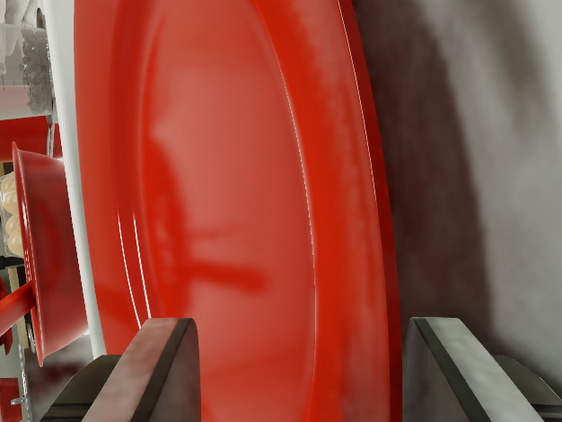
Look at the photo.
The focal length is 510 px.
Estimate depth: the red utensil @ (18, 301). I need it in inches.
about 12 inches
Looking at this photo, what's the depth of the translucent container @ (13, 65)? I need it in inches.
about 15 inches
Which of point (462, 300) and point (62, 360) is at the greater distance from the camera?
point (62, 360)
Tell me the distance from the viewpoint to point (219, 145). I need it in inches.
about 6 inches
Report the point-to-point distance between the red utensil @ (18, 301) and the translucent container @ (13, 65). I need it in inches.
about 7 inches
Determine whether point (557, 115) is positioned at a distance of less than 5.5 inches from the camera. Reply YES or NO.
YES
